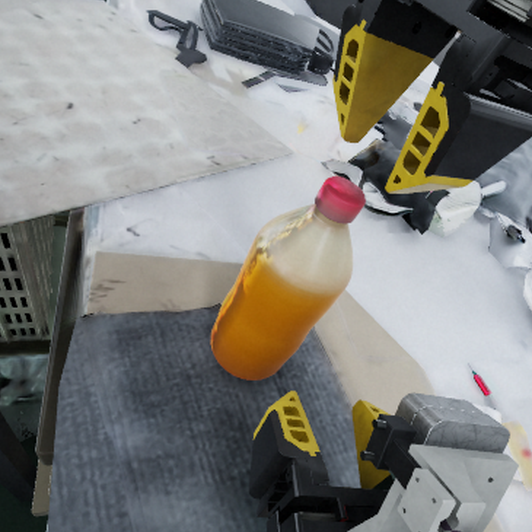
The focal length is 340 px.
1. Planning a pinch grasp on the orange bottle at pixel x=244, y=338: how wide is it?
79 millimetres
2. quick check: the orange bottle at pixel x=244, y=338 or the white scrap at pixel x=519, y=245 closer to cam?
the orange bottle
